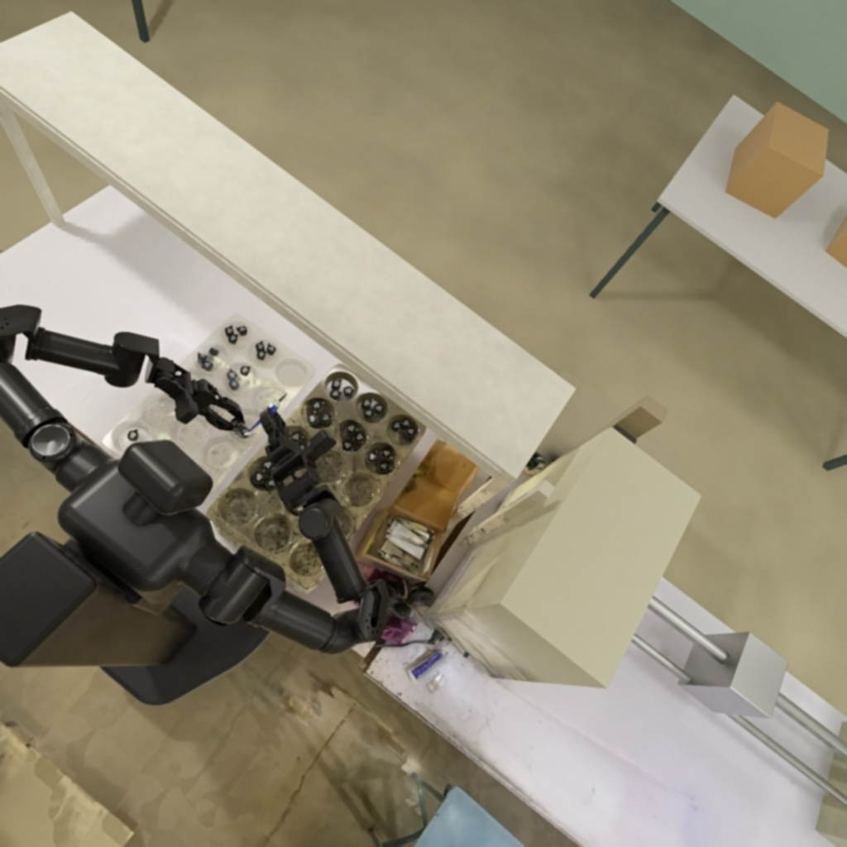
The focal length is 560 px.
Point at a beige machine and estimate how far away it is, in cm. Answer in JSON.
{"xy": [561, 612], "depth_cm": 118.2}
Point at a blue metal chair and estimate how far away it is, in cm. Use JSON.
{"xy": [468, 826], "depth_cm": 179.8}
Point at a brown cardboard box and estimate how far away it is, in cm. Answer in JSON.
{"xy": [437, 492], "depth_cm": 179.2}
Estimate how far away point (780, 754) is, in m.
1.69
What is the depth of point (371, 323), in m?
1.40
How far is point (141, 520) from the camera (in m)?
1.05
